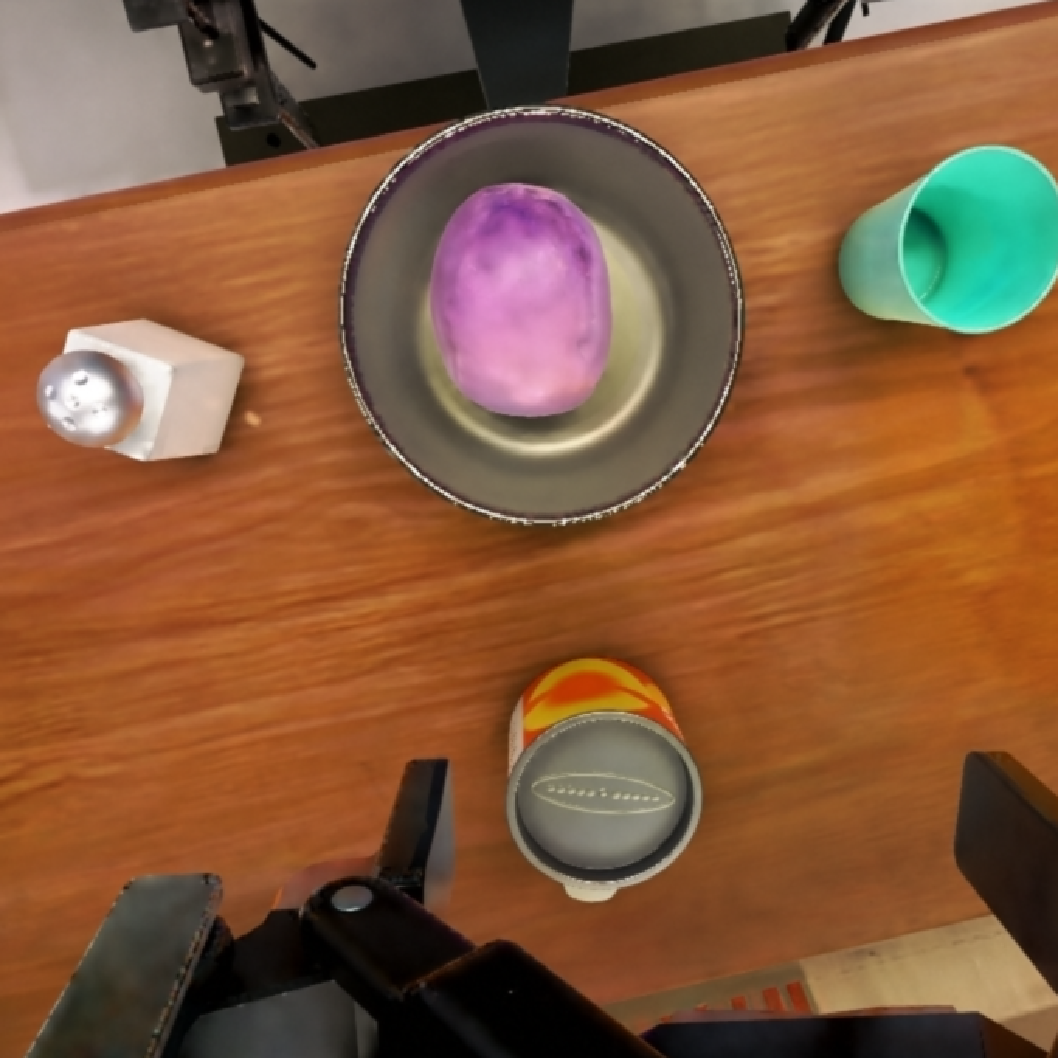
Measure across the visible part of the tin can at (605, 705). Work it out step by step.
Physical size ≈ 5.7 cm
Edge pixels: (510, 722), (664, 695)
Size in the image = √((664 - 510)² + (722 - 695)²) = 156 px
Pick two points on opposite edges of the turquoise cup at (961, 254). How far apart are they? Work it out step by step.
Physical size ≈ 4.9 cm
Edge pixels: (914, 181), (1008, 325)
Size in the image = √((1008 - 914)² + (325 - 181)²) = 172 px
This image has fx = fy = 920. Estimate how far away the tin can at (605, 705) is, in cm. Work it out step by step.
Distance = focal length × physical size / size in the image = 920 × 5.7 / 156 = 33.6 cm
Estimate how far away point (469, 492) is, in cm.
28.9
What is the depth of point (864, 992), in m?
0.402
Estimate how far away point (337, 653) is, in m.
0.342
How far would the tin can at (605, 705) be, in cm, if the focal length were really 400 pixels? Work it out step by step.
Distance = focal length × physical size / size in the image = 400 × 5.7 / 156 = 14.6 cm
